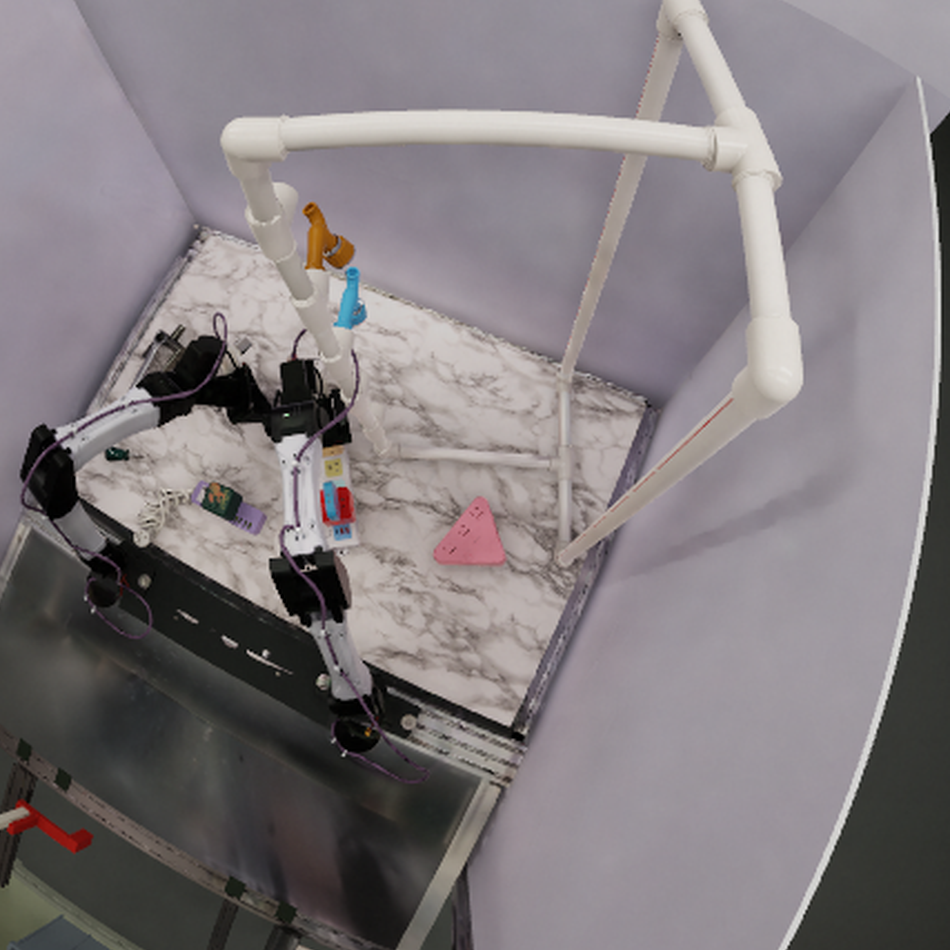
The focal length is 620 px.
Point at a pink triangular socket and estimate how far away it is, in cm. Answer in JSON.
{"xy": [457, 548], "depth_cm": 116.0}
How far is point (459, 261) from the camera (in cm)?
111.2
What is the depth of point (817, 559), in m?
0.387
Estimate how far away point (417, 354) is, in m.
1.300
